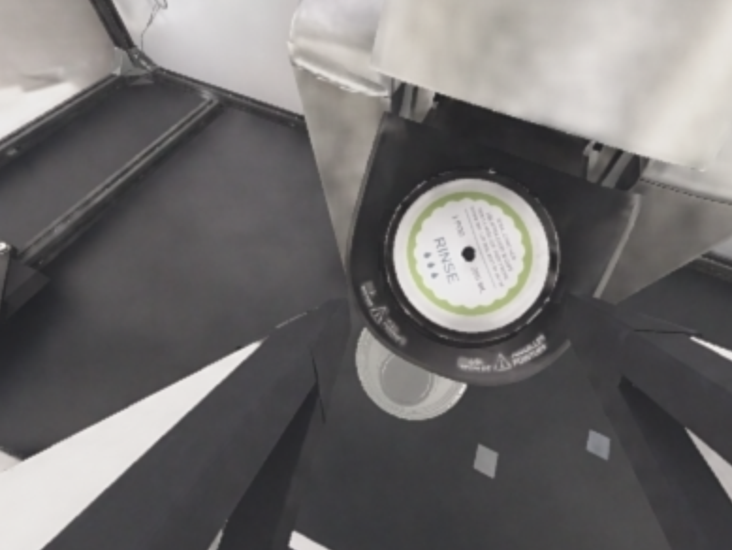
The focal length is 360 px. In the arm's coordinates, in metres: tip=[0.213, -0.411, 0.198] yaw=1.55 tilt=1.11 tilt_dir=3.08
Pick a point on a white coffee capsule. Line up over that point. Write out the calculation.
White coffee capsule: pixel (446, 281)
Going straight down, the gripper lands at: (393, 442)
Offset right in the image ~ 0.001 m
Offset up in the image ~ 0.024 m
Image right, in the arm's axes = (cos(yaw), sin(yaw)) = (cos(1.55), sin(1.55)) = (0.021, 1.000)
Image up, in the arm's axes = (-sin(yaw), cos(yaw)) = (-1.000, 0.021)
Move = offset right * image right + offset up * image up = 0.001 * (0.021, 1.000) + 0.024 * (-1.000, 0.021) = (-0.024, 0.002) m
Goal = tip + move = (0.213, -0.411) + (-0.024, 0.002) = (0.189, -0.409) m
Distance to move = sqrt((-0.024)**2 + 0.002**2) = 0.024 m
Lined up already (within 0.02 m)? 0.024 >= 0.02, so no
